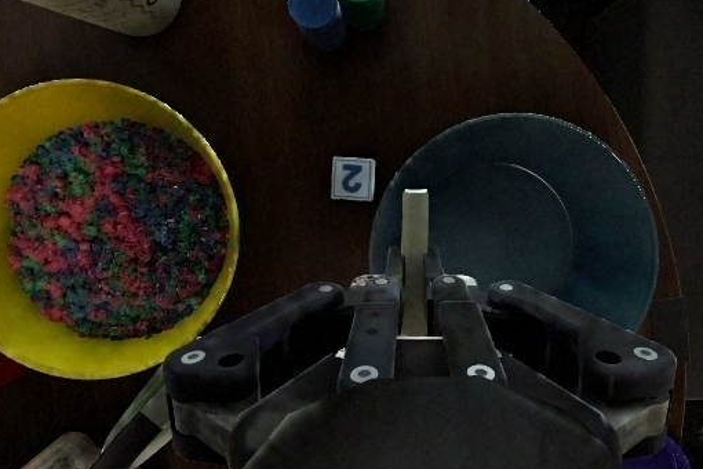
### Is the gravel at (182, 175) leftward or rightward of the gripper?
left

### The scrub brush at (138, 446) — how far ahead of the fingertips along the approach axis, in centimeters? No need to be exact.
~5 centimeters

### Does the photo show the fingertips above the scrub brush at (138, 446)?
yes

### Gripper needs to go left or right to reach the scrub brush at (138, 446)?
left

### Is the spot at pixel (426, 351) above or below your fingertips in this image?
below

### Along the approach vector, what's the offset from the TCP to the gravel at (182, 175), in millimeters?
~110 millimeters

